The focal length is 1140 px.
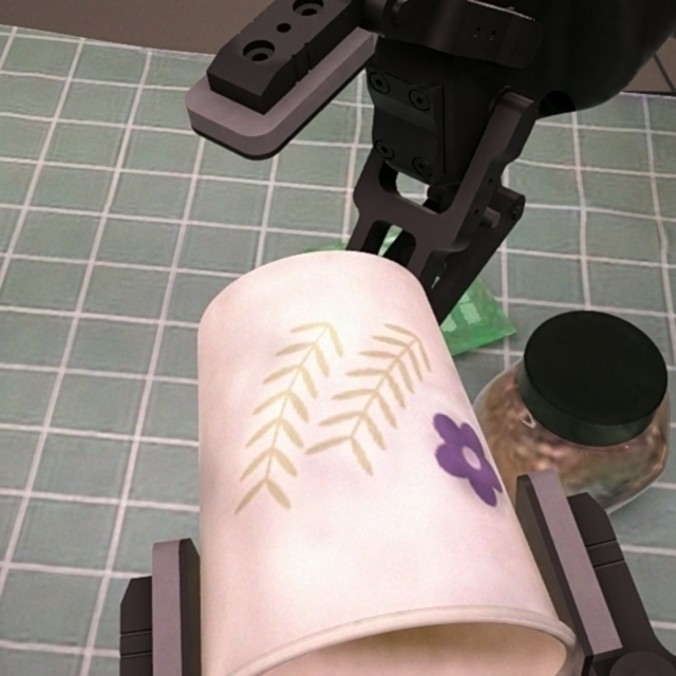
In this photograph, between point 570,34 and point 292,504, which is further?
point 570,34

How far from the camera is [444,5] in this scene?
0.250 meters

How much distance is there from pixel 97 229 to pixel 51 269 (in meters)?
0.039

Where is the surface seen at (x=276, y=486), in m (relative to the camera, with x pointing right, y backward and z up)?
(-0.011, -0.198, -0.026)

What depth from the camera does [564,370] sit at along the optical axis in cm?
51.0

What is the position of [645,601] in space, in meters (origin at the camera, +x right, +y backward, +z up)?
(0.145, -0.537, -0.124)

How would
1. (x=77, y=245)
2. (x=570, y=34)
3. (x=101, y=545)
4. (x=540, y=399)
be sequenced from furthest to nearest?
(x=77, y=245), (x=101, y=545), (x=540, y=399), (x=570, y=34)

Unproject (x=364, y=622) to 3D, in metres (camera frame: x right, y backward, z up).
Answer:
(0.004, -0.174, -0.044)

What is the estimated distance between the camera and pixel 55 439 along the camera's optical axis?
22.63 inches

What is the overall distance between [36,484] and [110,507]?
39mm

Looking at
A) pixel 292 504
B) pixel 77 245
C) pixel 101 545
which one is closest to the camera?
pixel 292 504

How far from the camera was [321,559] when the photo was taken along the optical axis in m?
0.185

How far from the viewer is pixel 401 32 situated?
242 mm

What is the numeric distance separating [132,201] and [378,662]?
0.482m

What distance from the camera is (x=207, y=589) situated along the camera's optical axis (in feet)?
0.667

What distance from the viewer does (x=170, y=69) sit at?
2.466 ft

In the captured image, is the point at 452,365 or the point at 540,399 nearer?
the point at 452,365

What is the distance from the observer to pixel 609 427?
1.619 ft

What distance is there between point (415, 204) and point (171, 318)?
0.329 meters

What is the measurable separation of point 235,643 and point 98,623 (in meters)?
0.351

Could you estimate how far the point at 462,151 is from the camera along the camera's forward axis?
0.980 feet

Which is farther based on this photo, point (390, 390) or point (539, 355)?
point (539, 355)

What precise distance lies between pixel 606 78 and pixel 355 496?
167mm
